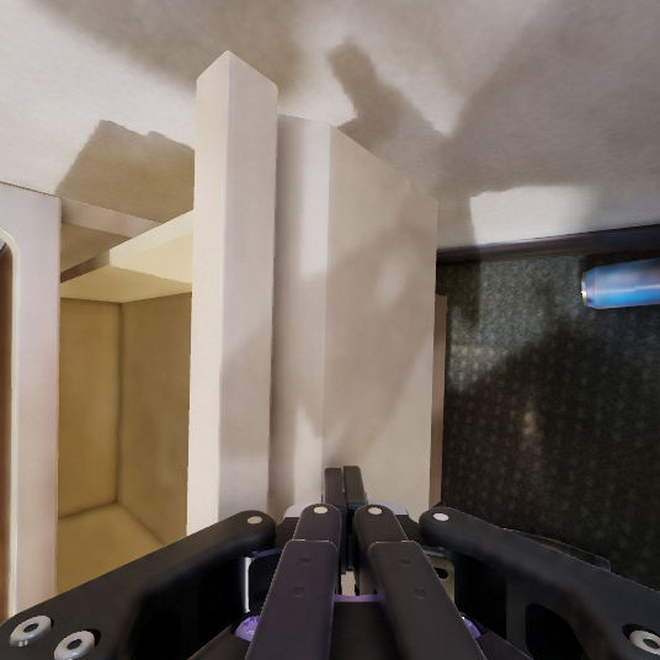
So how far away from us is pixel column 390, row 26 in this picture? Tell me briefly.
Looks like 196 millimeters.

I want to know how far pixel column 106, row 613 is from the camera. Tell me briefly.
Somewhere near 60 millimeters.

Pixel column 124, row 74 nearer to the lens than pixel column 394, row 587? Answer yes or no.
no

